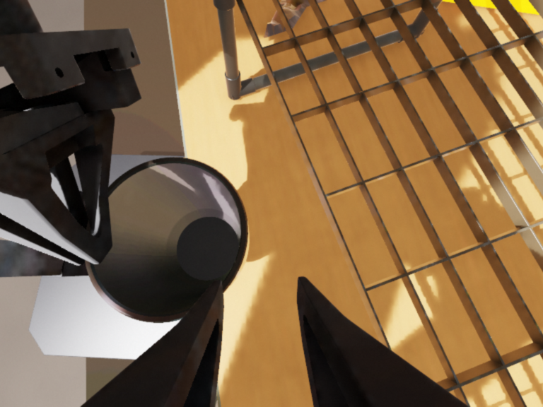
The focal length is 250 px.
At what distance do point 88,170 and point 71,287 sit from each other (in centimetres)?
81.6

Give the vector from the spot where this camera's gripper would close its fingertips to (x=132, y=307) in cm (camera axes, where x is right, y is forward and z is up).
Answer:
(-6.9, 2.3, -1.8)

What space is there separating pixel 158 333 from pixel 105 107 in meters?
0.753

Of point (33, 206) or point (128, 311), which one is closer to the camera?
point (33, 206)

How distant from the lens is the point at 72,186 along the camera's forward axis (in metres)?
0.134

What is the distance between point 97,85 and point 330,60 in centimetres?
30.0

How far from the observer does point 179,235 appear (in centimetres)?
22.9

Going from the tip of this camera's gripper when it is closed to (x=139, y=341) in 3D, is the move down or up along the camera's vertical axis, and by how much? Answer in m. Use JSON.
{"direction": "down", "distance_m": 0.345}

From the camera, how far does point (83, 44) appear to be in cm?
7.6

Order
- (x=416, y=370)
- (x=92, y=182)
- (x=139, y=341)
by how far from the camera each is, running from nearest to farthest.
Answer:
(x=416, y=370), (x=92, y=182), (x=139, y=341)

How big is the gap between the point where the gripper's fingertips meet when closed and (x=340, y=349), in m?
0.053

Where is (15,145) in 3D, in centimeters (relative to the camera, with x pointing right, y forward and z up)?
(-8.0, 7.6, 1.8)

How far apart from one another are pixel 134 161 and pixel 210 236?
729mm

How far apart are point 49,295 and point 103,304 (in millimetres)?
167

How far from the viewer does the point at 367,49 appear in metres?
0.333

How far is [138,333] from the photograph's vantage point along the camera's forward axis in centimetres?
69.2

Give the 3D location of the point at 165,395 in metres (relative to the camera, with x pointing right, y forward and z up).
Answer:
(-0.020, 0.047, -0.036)

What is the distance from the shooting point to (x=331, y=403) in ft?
0.264

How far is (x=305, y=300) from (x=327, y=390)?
2.8 cm

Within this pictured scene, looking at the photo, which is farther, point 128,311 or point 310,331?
point 128,311

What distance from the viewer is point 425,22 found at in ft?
1.069

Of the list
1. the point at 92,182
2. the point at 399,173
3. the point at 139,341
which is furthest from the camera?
the point at 139,341

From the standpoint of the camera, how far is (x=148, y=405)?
44mm

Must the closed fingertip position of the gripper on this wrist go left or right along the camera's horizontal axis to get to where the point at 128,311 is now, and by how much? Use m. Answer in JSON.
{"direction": "left", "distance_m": 0.069}

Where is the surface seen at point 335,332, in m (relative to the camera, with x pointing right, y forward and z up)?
(0.016, 0.066, -0.033)

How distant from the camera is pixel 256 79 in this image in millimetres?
315

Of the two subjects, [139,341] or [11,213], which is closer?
[11,213]
